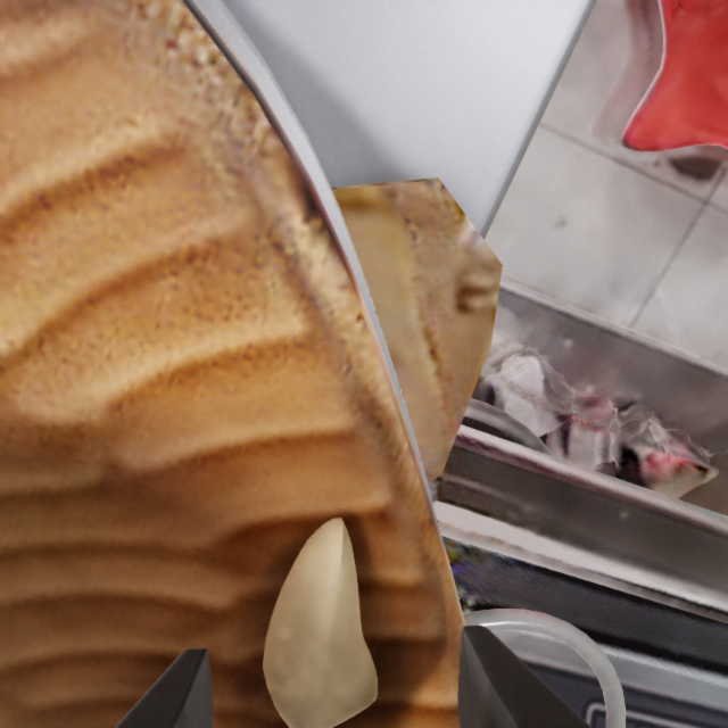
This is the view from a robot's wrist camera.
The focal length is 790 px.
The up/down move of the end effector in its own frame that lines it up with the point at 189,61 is 3.0 inches up.
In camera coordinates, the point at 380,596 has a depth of 4.4 inches.
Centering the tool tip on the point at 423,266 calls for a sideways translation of 1.1 inches to the right.
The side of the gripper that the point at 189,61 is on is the left.
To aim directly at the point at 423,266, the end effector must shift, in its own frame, up.
